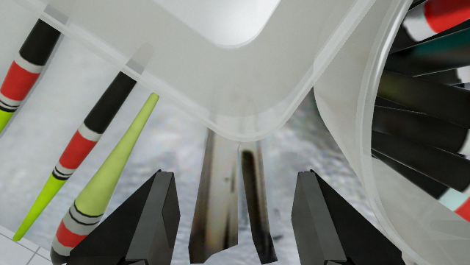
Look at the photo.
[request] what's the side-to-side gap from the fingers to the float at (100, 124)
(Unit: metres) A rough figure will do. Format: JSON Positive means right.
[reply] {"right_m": -0.06}
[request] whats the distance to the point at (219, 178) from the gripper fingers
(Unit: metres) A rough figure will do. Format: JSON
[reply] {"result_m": 0.01}
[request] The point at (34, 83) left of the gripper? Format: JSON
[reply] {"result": true}
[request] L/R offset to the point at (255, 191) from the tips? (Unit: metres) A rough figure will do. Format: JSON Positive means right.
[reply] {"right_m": 0.01}
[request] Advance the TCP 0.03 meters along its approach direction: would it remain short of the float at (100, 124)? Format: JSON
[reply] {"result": false}
